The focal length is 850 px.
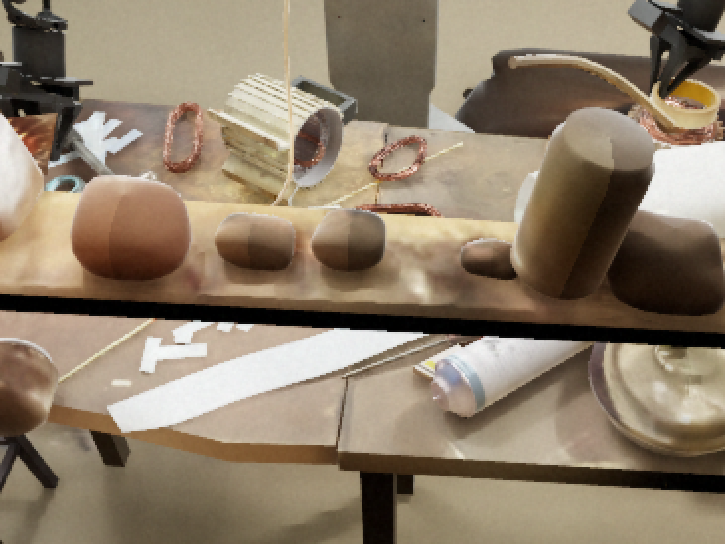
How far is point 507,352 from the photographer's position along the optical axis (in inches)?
34.31

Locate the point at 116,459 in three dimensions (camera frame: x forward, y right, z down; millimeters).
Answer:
(1798, -499, 387)

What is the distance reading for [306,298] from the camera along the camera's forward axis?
702 mm

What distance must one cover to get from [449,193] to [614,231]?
1.777ft

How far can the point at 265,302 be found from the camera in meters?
0.700

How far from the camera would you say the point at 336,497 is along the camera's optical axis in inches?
68.68

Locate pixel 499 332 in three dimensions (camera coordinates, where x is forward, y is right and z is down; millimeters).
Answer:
(689, 112, 49)

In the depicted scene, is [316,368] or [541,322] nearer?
[541,322]

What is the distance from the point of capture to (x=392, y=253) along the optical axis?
0.740m

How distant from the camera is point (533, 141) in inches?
49.20

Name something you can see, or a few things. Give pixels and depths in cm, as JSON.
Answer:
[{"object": "long white strip", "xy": [302, 358], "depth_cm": 95.4}, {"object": "yellow tape roll", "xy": [700, 120], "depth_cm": 104.0}, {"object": "brown jar", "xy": [565, 201], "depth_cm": 62.1}]

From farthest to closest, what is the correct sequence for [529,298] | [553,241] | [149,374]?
[149,374] > [529,298] > [553,241]

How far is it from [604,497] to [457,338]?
957 mm

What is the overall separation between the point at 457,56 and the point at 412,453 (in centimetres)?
235.3

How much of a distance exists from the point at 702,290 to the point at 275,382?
466 mm

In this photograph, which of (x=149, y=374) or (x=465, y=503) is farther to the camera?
(x=465, y=503)

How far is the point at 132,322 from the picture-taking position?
3.299ft

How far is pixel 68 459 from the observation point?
183.1 centimetres
